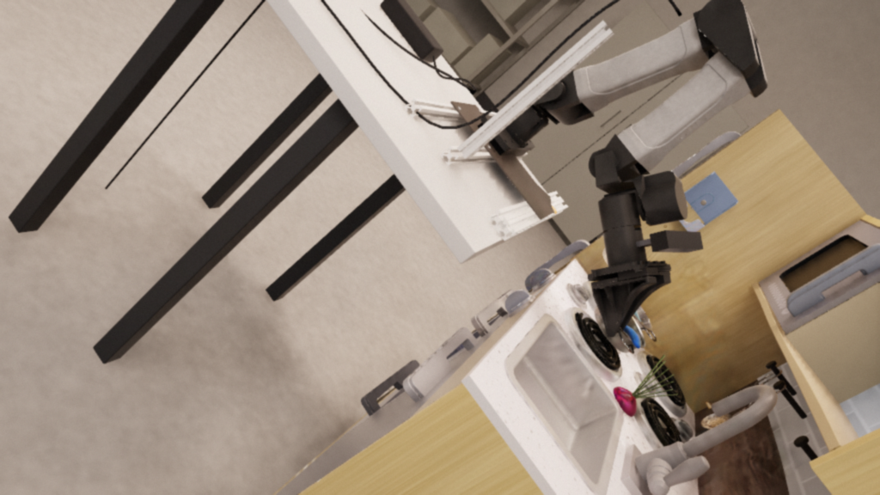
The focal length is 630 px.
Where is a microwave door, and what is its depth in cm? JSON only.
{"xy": [791, 301], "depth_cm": 88.5}
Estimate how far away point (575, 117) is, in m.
1.061
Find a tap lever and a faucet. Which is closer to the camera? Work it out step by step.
Tap lever: at (678, 474), depth ≈ 73.2 cm
Faucet: at (739, 399), depth ≈ 81.5 cm
Compare the depths: 73.2 < 81.5
Closer to the camera: tap lever
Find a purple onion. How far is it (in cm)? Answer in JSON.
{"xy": [629, 402], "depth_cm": 93.0}
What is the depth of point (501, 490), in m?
0.651
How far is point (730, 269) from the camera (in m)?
1.174
